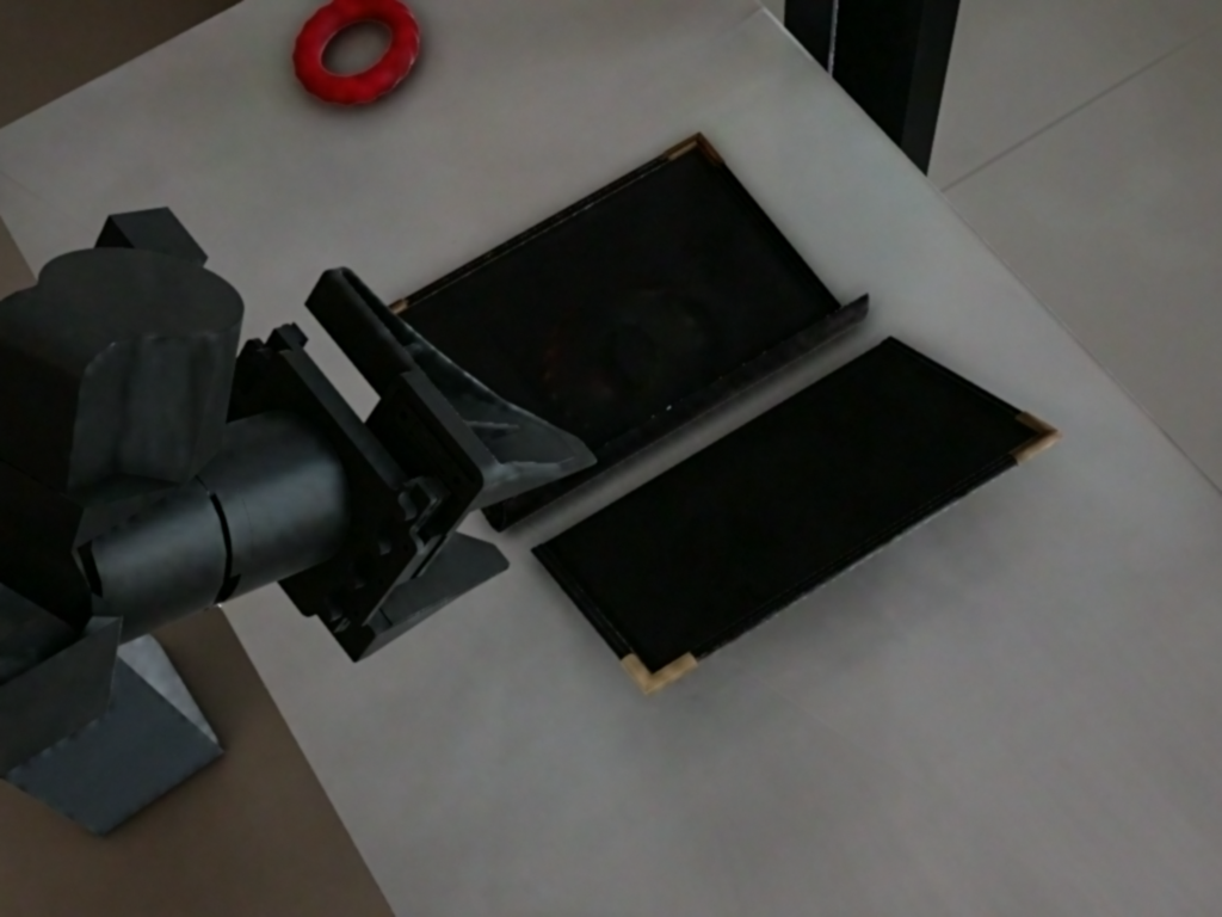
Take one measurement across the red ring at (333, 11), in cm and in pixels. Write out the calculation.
Actual size ≈ 7.4 cm
Edge pixels: (292, 52), (417, 52)
Apparent size = 417 - 292 = 125 px
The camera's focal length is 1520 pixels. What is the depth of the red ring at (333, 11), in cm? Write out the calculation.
Depth = focal length × actual size / apparent size = 1520 × 7.4 / 125 = 90.0 cm
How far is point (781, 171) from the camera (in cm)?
86.4
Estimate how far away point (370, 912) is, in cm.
142.7
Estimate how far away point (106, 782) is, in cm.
139.9
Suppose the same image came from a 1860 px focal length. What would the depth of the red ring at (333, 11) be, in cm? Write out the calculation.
Depth = focal length × actual size / apparent size = 1860 × 7.4 / 125 = 110.1 cm
